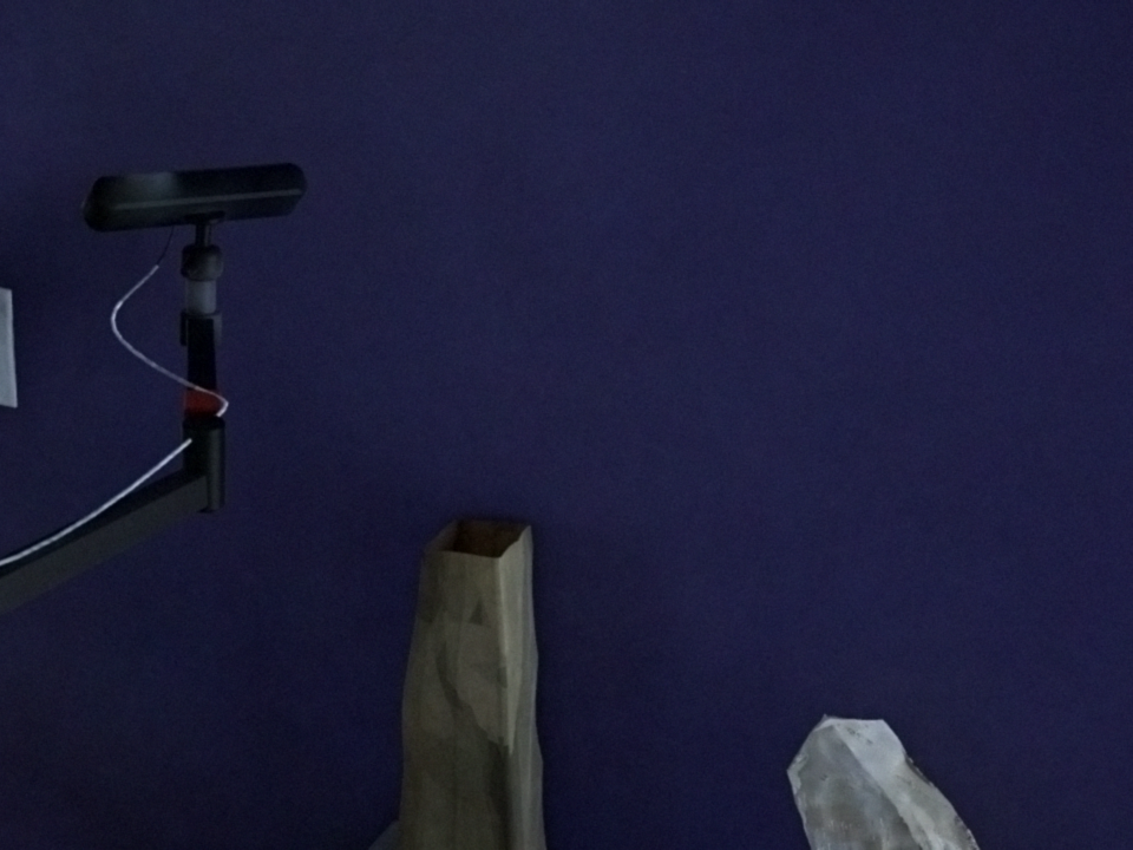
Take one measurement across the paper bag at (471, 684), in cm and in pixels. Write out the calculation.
Actual size: about 11.9 cm
Endpoints: (405, 684), (535, 684)
Apparent size = 535 - 405 = 130 px
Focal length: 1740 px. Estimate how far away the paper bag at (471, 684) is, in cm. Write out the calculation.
Distance from the camera = focal length * actual size / apparent size = 1740 * 11.9 / 130 = 159.3 cm
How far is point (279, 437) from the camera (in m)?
1.643
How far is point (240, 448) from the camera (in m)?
1.667
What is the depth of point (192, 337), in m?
1.256
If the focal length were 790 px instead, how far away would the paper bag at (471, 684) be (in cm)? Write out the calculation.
Distance from the camera = focal length * actual size / apparent size = 790 * 11.9 / 130 = 72.3 cm
